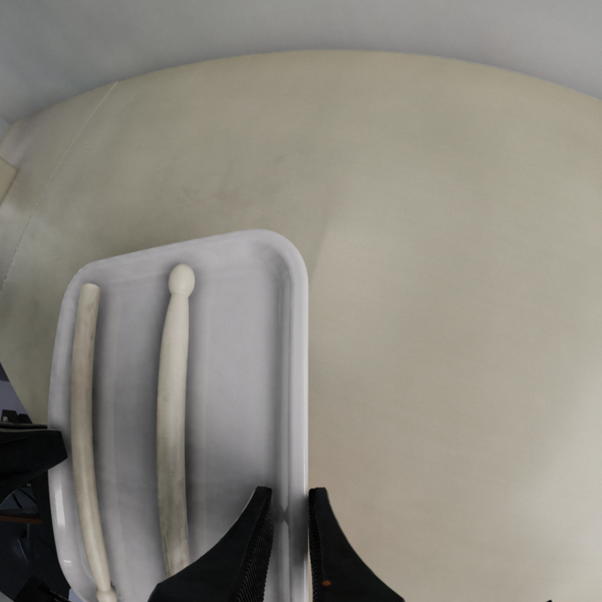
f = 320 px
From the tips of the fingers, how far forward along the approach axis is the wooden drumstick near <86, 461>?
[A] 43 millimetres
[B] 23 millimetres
[B] 23 millimetres

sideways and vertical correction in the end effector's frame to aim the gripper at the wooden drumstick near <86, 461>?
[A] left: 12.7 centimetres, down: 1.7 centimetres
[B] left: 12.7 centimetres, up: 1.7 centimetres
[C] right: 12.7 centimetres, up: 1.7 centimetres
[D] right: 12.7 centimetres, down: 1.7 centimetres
[A] left: 12.7 centimetres, down: 1.7 centimetres

